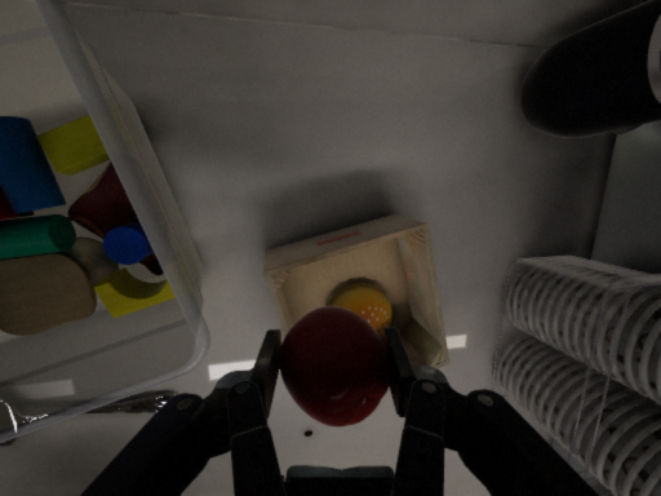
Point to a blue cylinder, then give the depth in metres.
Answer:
[17, 145], 0.191 metres

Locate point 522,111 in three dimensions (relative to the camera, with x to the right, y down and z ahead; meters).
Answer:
(0.188, -0.134, 0.282)

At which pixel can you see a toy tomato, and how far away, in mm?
[354,370], 120 mm

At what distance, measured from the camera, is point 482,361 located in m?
0.348

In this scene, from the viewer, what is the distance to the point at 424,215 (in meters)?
0.291

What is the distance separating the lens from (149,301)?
225 mm

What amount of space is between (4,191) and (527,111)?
0.425 metres

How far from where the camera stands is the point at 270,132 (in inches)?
9.70

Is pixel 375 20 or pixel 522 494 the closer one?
pixel 522 494

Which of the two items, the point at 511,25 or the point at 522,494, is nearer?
the point at 522,494

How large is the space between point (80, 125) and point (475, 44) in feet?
1.091

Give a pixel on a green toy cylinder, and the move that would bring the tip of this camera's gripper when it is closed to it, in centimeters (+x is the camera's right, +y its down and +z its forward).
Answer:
(50, 240), offset (-20.0, -5.5, 4.9)

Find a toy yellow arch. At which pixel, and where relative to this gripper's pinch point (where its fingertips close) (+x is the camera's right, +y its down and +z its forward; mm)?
(119, 300), offset (-163, -10, 65)

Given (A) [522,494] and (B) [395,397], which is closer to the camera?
(A) [522,494]

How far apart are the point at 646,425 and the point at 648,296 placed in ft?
0.340

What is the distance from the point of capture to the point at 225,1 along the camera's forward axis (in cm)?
20.3

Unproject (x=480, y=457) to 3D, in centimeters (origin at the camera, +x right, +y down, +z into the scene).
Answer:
(5.3, 7.3, 10.1)

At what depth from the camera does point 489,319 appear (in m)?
0.337

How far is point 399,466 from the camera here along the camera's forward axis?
76 millimetres

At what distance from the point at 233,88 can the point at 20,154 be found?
0.494ft

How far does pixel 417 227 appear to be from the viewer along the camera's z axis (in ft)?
0.731

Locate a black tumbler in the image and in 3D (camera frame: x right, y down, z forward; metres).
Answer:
(598, 91), at (0.195, -0.114, 0.209)
